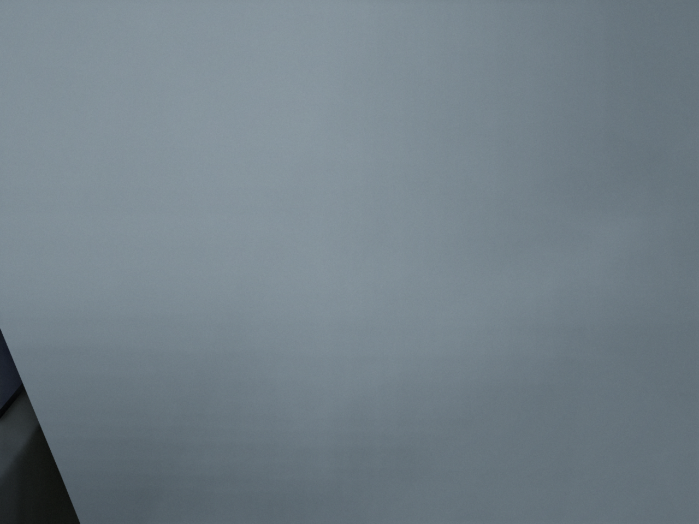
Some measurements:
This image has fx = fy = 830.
What depth does the camera see pixel (x=412, y=423) at? Report lengths in cm. Number only.
Answer: 4.8
What's the range from the camera to pixel (x=380, y=492)? Report lengths in cm. Number only.
Answer: 4.8
Along the viewing direction, how far away is pixel (x=634, y=493)? Report lengths in cm. Number only.
Answer: 4.7
I'd like the distance from the camera to pixel (x=554, y=236). Report lengths in cm. Number only.
Answer: 4.7
